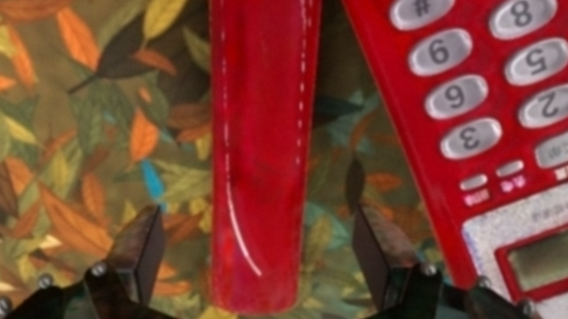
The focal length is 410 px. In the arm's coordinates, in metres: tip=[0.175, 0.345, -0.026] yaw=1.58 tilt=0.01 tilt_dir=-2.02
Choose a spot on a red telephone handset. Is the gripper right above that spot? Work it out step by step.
Red telephone handset: at (258, 188)
Spot straight below the gripper: (257, 184)
Gap right in the picture ≈ 0.001 m
Gap up in the picture ≈ -0.003 m
Picture right, in the arm's axes = (cos(yaw), sin(yaw)) = (cos(1.58), sin(1.58)) = (-0.009, 1.000)
Picture up, in the arm's axes = (-sin(yaw), cos(yaw)) = (-1.000, -0.009)
Move = gap right × picture right + gap up × picture up = 0.001 × (-0.009, 1.000) + (-0.003) × (-1.000, -0.009) = (0.003, 0.001) m
New position = tip + move = (0.175, 0.345) + (0.003, 0.001) = (0.178, 0.346) m
Length of the move = √(0.003² + 0.001²) = 0.003 m
Lined up (within 0.02 m)? 0.003 < 0.02, so yes
